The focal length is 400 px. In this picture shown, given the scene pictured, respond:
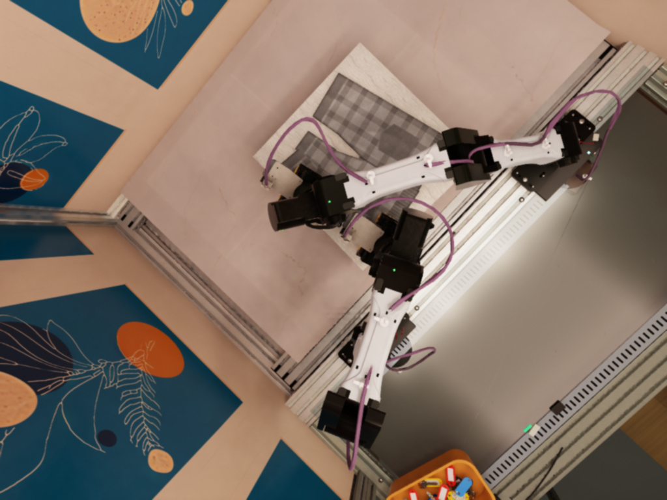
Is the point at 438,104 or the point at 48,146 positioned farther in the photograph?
the point at 438,104

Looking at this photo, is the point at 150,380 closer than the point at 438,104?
Yes

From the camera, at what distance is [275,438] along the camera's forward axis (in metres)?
0.941

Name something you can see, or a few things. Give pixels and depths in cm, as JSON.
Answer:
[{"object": "board", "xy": [360, 58], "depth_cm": 92.2}]

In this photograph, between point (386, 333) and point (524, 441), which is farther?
point (524, 441)

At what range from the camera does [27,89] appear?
725 mm

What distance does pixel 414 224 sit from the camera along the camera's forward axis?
687 mm

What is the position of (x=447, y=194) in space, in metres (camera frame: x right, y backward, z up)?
(0.283, -0.997, 0.138)

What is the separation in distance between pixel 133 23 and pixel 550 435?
1301 mm

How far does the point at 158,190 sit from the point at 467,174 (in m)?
0.847

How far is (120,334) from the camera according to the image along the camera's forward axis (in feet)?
2.785

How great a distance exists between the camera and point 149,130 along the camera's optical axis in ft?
3.477

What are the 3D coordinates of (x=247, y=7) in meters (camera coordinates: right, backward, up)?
(-0.216, -1.010, 0.608)

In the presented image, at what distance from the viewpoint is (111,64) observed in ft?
2.706

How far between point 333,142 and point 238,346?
24.90 inches

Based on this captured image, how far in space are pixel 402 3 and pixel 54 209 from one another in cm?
99.8

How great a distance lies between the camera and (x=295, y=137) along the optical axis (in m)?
0.952

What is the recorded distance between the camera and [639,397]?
0.945m
